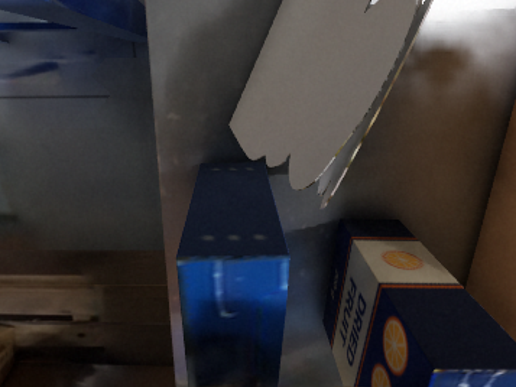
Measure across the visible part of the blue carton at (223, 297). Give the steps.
Actual size ≈ 4.9 cm
Endpoints: (179, 297), (286, 297)
Size in the image = 286 - 179 = 107 px
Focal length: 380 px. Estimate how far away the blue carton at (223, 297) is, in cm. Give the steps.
Depth = focal length × actual size / size in the image = 380 × 4.9 / 107 = 17.4 cm
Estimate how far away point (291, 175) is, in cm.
18.3
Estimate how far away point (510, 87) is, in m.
0.271
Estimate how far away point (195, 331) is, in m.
0.183
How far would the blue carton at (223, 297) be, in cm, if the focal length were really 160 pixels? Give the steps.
Depth = focal length × actual size / size in the image = 160 × 4.9 / 107 = 7.3 cm
